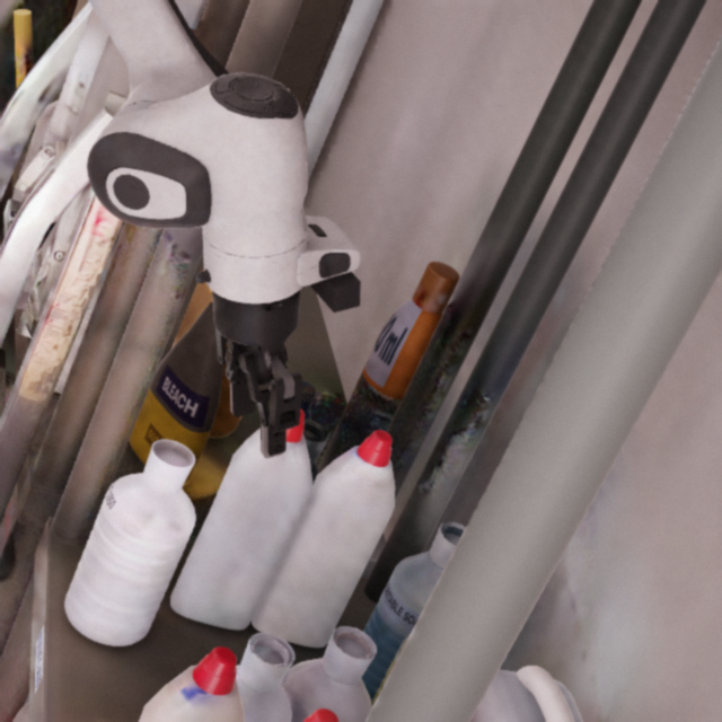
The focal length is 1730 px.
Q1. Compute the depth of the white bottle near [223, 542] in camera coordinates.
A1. 1.75 metres

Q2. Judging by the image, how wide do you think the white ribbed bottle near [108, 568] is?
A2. 0.09 metres

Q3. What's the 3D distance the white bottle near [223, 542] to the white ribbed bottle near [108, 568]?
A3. 0.13 metres

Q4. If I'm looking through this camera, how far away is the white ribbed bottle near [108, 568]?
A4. 1.67 metres

